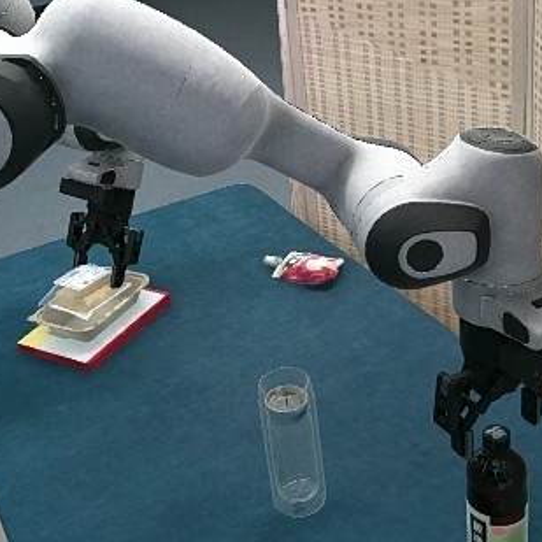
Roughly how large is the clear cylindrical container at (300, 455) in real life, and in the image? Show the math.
Physical size ≈ 19.1 cm
Edge pixels: (282, 366), (300, 517)
Size in pixels = √((300 - 282)² + (517 - 366)²) = 152 px
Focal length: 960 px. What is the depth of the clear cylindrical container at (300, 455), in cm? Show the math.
Distance from the camera = focal length × physical size / size in pixels = 960 × 19.1 / 152 = 120.6 cm
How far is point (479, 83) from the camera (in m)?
1.571
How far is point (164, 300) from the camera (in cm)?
164.8
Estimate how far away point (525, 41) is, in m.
1.478
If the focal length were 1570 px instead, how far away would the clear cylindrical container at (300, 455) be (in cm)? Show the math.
Distance from the camera = focal length × physical size / size in pixels = 1570 × 19.1 / 152 = 197.3 cm
